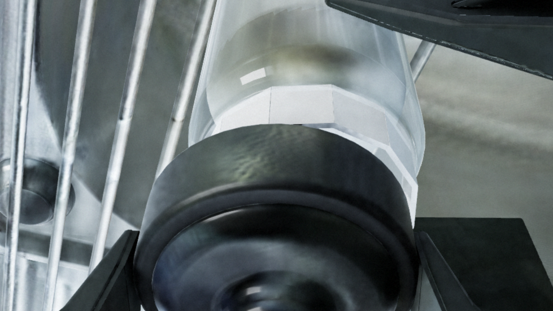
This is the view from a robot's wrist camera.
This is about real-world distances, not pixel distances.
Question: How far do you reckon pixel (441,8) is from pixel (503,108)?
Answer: 361 mm

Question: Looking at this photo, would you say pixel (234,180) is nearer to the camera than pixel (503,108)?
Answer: yes

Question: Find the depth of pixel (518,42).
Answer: 131 mm

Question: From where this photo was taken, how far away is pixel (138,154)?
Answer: 353 mm

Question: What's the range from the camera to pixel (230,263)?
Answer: 121 mm

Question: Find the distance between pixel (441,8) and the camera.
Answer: 148 mm

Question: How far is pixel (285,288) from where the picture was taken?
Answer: 121 mm

